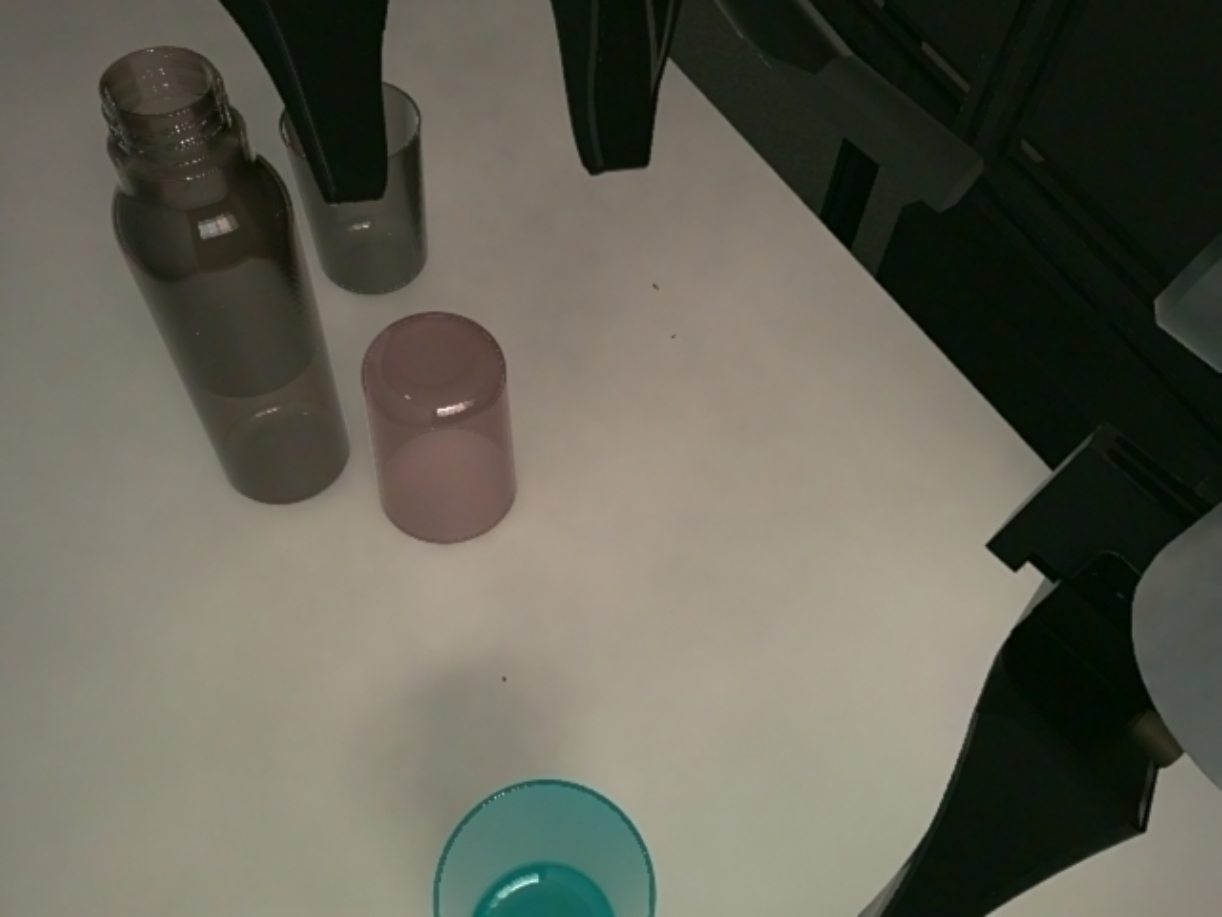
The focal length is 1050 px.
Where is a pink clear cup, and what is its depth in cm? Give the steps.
Position in the image: (421, 455)
Edge pixels: (368, 434), (511, 420)
Size in the image = sqrt((511 - 368)^2 + (434 - 420)^2) = 144 px
Real size: about 6.3 cm
Depth = focal length * real size / size in the image = 1050 * 6.3 / 144 = 45.9 cm
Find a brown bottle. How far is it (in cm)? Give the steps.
Position in the image: (249, 333)
Edge pixels: (147, 310), (301, 238)
Size in the image = sqrt((301 - 147)^2 + (310 - 238)^2) = 170 px
Real size: about 6.5 cm
Depth = focal length * real size / size in the image = 1050 * 6.5 / 170 = 40.1 cm
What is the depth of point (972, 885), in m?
0.14
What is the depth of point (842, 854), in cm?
44.1
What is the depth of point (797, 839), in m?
0.44
